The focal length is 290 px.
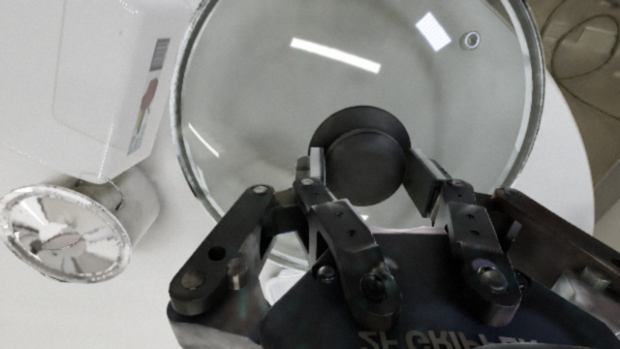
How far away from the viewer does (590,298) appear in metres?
0.080

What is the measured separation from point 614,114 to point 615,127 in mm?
52

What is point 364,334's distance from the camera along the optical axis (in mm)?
65

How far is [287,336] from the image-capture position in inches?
2.55

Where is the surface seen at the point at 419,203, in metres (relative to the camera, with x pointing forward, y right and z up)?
(0.143, 0.054, -0.014)

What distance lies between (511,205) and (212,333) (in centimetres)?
11.1

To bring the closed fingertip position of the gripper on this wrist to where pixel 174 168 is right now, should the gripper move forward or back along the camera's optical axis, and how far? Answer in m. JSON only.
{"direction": "forward", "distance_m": 0.111}

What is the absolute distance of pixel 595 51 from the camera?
0.901 m

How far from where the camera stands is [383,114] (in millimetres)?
163

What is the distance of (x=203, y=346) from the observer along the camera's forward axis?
77mm

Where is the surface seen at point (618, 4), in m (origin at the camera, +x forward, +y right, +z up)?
(0.841, 0.896, 0.494)

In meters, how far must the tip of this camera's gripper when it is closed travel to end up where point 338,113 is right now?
0.030

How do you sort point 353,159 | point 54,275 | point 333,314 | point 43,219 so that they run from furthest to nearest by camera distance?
1. point 54,275
2. point 43,219
3. point 353,159
4. point 333,314

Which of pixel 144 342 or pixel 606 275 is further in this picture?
pixel 144 342

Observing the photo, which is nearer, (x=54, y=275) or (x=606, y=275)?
(x=606, y=275)

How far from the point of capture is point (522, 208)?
0.351ft

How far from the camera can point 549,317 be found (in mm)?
71

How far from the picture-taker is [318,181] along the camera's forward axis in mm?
121

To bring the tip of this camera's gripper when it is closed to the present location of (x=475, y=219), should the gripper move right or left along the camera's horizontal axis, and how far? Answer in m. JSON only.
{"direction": "right", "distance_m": 0.023}

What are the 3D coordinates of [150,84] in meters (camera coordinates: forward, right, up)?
(0.207, -0.114, 0.064)

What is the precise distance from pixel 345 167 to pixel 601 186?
1467mm

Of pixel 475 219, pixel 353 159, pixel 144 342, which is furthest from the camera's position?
pixel 144 342

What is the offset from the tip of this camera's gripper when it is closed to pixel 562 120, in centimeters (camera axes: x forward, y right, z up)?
(9.0, 19.4, 4.0)

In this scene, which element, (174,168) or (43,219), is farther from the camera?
(174,168)

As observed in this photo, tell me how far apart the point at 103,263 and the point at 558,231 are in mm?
302

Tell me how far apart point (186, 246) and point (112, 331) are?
0.200m
